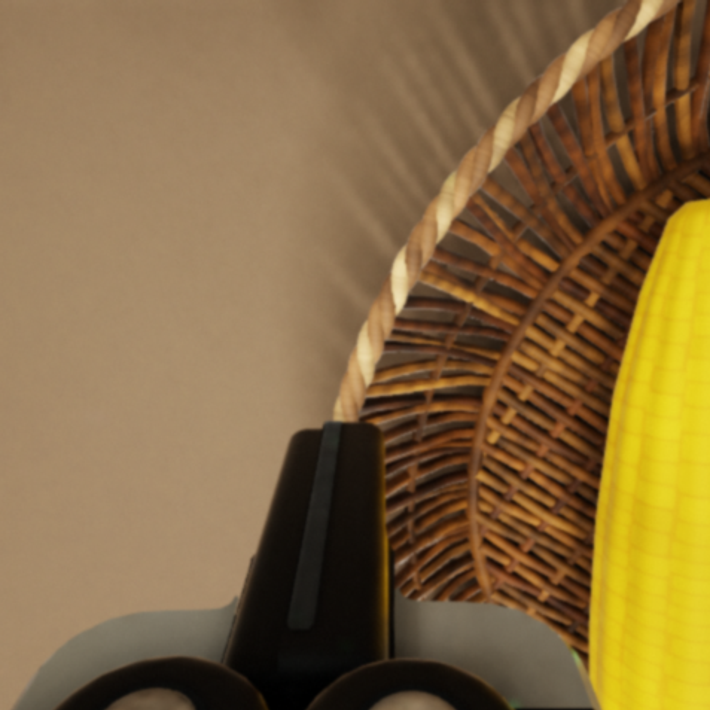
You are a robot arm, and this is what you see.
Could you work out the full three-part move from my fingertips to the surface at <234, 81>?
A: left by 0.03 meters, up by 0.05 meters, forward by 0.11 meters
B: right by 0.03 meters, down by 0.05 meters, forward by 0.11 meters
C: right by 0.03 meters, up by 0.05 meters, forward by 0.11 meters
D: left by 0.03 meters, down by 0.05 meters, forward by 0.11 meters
A: left by 0.03 meters, up by 0.05 meters, forward by 0.11 meters
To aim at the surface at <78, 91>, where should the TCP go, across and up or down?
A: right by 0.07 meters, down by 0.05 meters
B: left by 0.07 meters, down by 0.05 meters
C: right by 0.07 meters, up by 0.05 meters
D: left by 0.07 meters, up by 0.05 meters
D: left by 0.07 meters, up by 0.05 meters
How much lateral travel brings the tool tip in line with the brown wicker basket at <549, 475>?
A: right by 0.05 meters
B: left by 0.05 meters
A: right by 0.05 meters
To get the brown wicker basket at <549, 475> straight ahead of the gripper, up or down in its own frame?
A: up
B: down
B: down
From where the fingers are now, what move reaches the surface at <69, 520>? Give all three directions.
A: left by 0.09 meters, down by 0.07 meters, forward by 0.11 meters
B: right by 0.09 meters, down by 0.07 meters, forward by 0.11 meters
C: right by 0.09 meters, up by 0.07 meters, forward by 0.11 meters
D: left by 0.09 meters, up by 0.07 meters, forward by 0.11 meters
A: left by 0.09 meters, down by 0.07 meters, forward by 0.11 meters
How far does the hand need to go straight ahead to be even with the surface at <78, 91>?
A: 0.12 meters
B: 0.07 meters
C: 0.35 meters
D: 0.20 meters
A: 0.12 meters
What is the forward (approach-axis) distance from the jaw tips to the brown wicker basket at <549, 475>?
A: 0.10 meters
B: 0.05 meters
A: 0.10 meters
